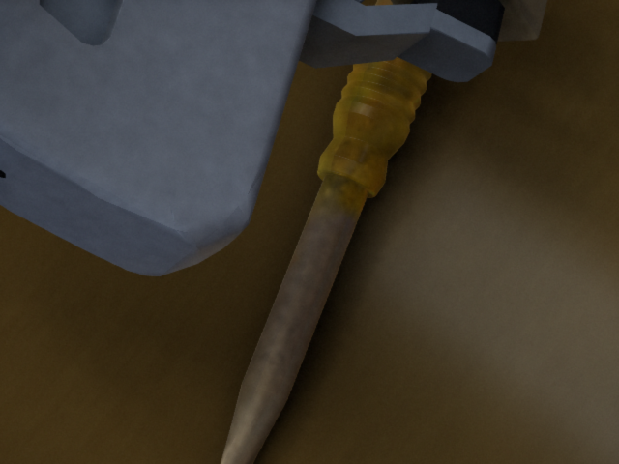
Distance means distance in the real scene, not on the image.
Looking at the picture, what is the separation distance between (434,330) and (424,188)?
0.043 meters

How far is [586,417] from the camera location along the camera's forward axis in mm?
400

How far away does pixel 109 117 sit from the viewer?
32.2 centimetres

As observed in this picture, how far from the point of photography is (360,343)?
1.454 ft

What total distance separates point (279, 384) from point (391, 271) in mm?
43

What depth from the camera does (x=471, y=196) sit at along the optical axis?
1.464 feet

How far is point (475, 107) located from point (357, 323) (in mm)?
68

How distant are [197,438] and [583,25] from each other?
0.153 m

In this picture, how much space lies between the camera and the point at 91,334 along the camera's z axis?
0.493 meters

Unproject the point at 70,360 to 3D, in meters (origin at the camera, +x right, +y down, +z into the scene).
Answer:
(-0.070, 0.038, 0.493)

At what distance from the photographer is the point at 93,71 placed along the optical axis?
32.3 cm

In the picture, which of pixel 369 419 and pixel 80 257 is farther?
pixel 80 257

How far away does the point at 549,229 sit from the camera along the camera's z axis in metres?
0.429

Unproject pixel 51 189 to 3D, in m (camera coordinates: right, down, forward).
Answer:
(-0.050, -0.008, 0.325)

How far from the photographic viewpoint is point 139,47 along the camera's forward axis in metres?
0.328

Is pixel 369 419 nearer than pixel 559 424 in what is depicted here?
No

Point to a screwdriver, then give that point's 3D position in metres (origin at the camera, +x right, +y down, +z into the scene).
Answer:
[298, 305], at (-0.003, 0.019, 0.442)

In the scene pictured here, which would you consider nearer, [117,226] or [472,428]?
[117,226]
